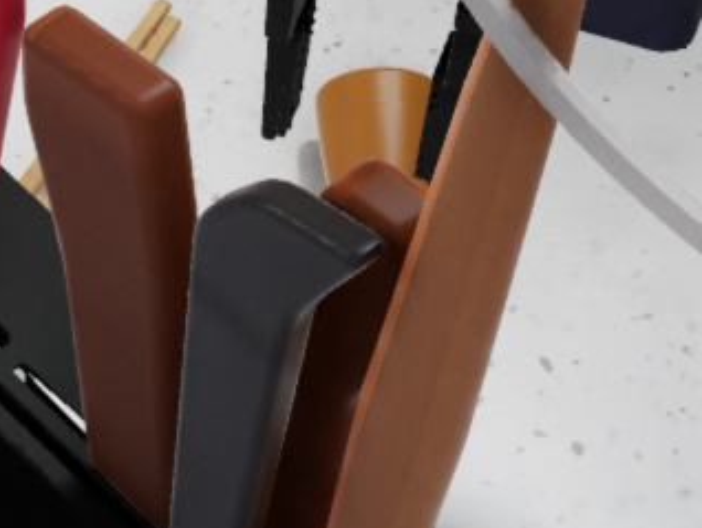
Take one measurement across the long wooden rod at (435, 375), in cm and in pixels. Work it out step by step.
Real span ~ 1.9 cm
Opposite edges: (373, 355), (481, 390)
Span in pixels = sqrt((481 - 373)**2 + (390 - 355)**2) = 114 px
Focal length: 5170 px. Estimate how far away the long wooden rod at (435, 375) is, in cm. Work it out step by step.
Depth = focal length * real span / span in pixels = 5170 * 1.9 / 114 = 86.2 cm
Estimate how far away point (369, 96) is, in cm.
134.7
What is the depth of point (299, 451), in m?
0.932
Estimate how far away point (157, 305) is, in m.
0.914
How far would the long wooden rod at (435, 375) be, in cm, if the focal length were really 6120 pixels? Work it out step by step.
Depth = focal length * real span / span in pixels = 6120 * 1.9 / 114 = 102.0 cm
